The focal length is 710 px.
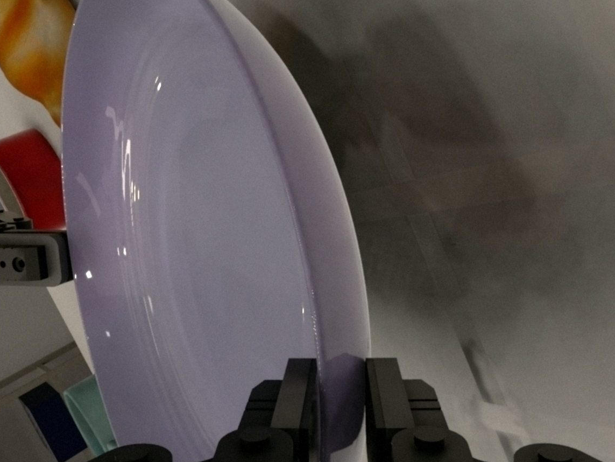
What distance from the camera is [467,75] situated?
0.673ft

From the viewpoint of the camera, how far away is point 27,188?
60.4 centimetres

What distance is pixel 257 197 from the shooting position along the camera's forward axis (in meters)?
0.205

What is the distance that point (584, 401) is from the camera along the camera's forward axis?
227 mm

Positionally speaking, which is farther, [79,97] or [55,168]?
[55,168]

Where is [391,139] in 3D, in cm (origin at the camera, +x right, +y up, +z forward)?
(2.9, 3.2, 24.6)

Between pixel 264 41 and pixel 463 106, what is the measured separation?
72mm

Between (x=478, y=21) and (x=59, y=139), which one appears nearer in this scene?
(x=478, y=21)

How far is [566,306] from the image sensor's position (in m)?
0.215

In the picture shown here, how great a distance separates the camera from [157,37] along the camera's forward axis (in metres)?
0.238

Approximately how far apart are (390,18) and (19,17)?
0.905 ft

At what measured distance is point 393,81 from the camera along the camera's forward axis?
0.231 metres

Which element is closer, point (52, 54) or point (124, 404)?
point (124, 404)

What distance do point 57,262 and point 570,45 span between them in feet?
0.717

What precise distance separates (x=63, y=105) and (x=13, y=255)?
6.8cm

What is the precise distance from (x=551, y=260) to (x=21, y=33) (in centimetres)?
33.1

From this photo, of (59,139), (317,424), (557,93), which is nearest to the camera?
(317,424)

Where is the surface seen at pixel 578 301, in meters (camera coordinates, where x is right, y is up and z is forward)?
(0.081, -0.021, 0.210)

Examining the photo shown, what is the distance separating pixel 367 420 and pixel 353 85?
0.445ft

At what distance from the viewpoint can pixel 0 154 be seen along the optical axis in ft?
1.991

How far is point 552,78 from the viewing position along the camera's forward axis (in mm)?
183

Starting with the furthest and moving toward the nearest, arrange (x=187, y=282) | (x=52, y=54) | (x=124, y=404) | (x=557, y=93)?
(x=52, y=54) → (x=124, y=404) → (x=187, y=282) → (x=557, y=93)

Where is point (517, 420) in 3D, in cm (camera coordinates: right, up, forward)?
(7.7, -7.0, 26.0)
